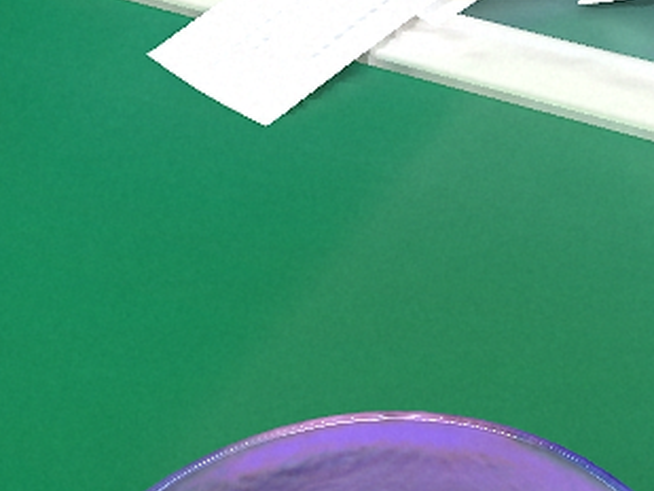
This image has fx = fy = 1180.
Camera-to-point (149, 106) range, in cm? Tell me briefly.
About 49.8 cm.
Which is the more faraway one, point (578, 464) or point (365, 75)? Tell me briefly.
Point (365, 75), I'd say.
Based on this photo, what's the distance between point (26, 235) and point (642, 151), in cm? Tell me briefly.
Estimated: 23.3 cm.
